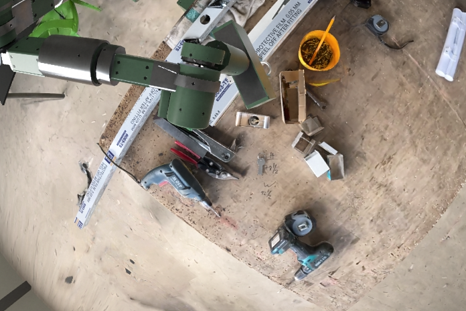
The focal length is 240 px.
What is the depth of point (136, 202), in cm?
171.0
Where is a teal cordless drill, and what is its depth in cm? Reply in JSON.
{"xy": [310, 258], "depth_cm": 73.2}
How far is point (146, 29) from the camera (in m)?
1.564
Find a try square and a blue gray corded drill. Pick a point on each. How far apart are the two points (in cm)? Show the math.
Try square: at (191, 145), depth ≈ 74.0 cm
Blue gray corded drill: at (187, 185), depth ≈ 70.8 cm
Offset across the image ≈ 12.0 cm
Depth offset = 74.0 − 70.8 = 3.2 cm
Distance = √(offset across the image² + depth offset²) = √(12.0² + 3.2²) = 12.4 cm
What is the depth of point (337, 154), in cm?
73.4
